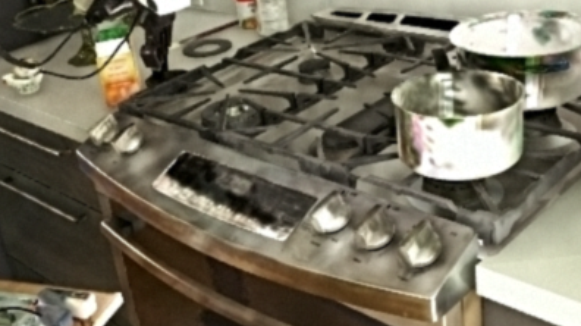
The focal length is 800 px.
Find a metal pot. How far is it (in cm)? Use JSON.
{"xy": [451, 115], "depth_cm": 118.0}
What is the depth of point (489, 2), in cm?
154.7
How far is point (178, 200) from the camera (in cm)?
121.5
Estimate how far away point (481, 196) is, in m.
1.011
